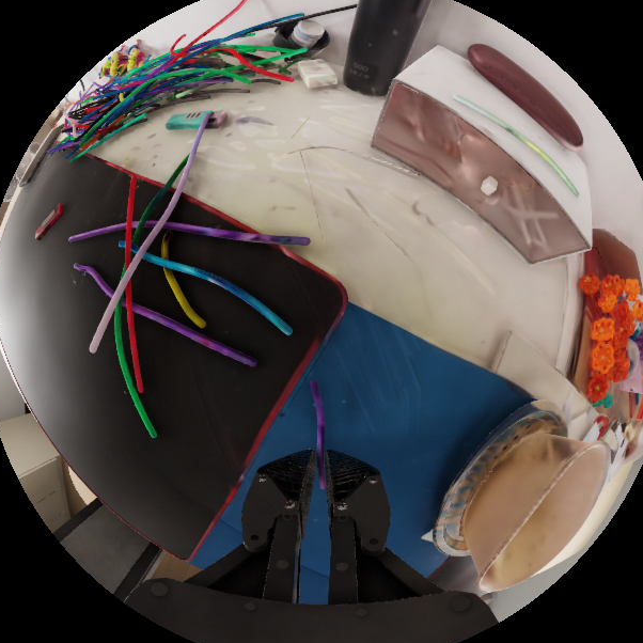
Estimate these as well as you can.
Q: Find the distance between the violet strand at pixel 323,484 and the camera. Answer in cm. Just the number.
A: 14.4
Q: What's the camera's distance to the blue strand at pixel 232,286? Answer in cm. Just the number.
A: 16.2
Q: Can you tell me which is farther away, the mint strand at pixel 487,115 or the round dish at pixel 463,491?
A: round dish
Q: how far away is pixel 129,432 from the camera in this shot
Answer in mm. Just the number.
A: 163
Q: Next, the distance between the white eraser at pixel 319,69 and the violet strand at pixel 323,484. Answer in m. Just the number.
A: 0.423
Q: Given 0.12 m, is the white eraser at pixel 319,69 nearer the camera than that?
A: no
